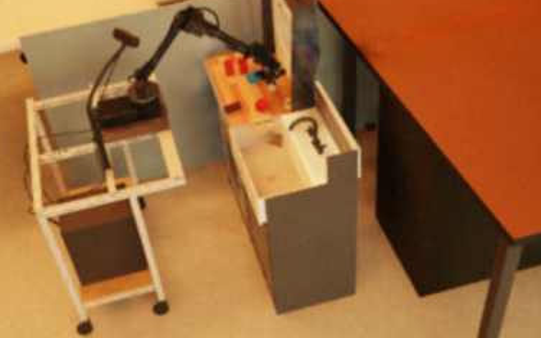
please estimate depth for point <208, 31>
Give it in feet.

6.9 ft.

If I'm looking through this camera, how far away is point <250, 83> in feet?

8.1 ft.

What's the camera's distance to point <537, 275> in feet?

8.1 ft.

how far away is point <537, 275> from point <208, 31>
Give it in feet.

4.4 ft.

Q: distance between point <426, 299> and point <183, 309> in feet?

2.7 ft.

